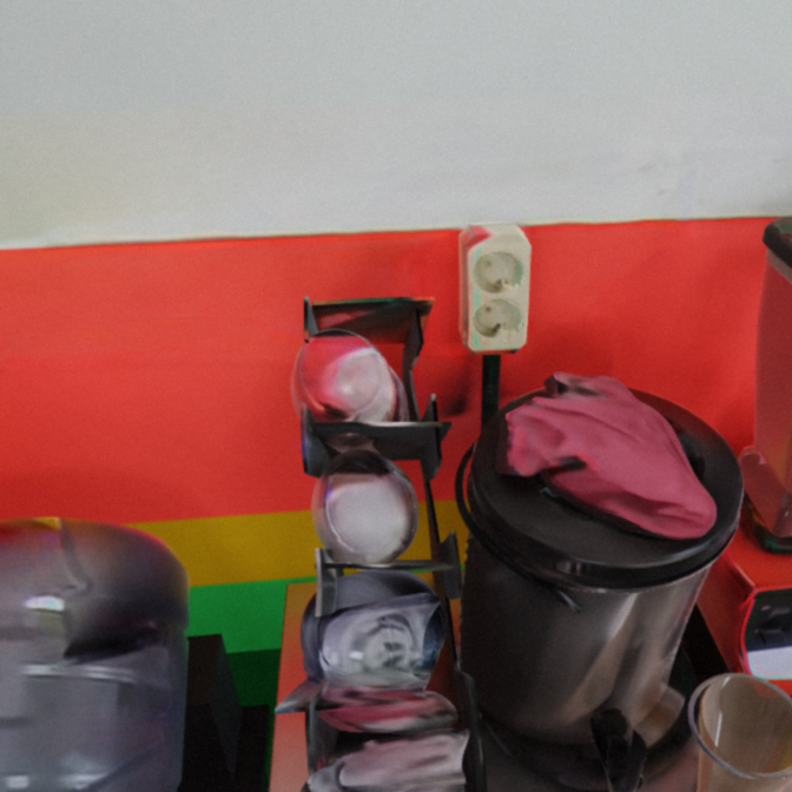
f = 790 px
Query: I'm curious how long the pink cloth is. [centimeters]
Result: 16 cm
